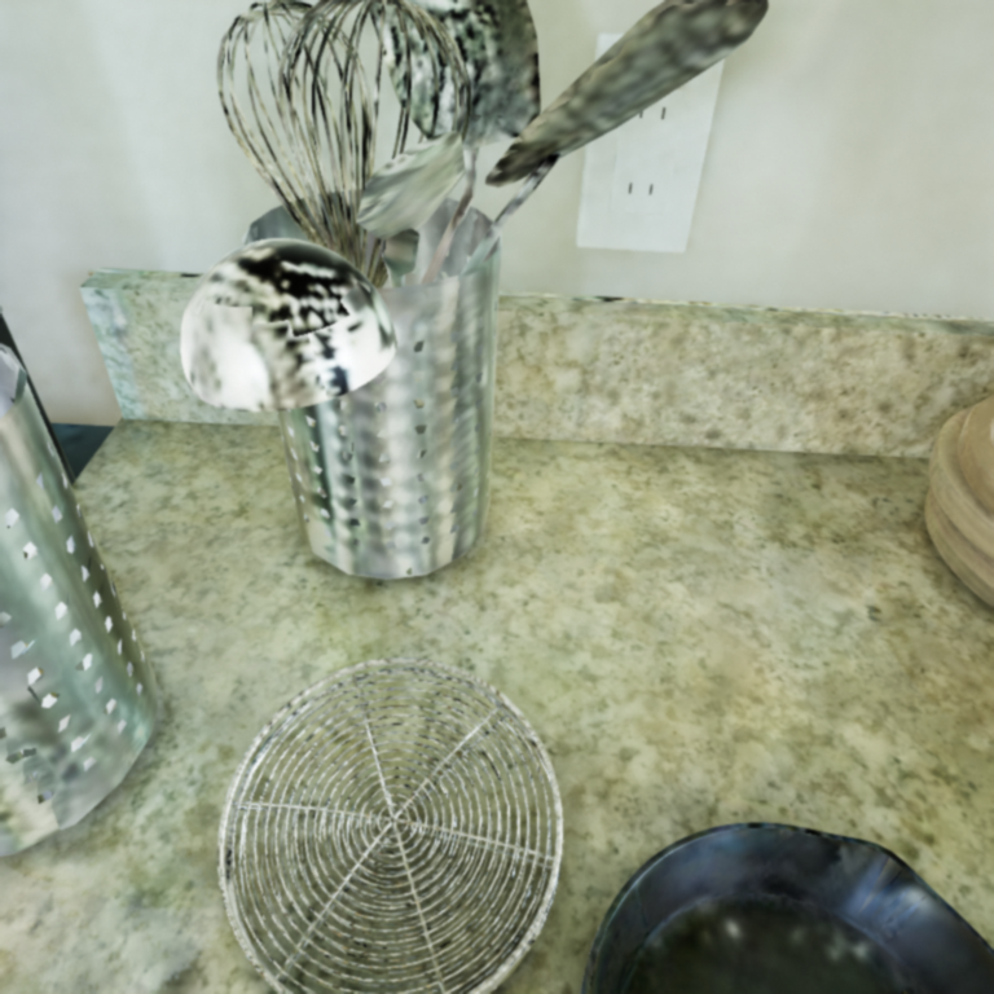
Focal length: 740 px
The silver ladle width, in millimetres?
58 mm.

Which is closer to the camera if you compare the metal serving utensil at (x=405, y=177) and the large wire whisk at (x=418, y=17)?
The metal serving utensil.

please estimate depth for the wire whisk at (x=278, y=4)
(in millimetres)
334 mm.

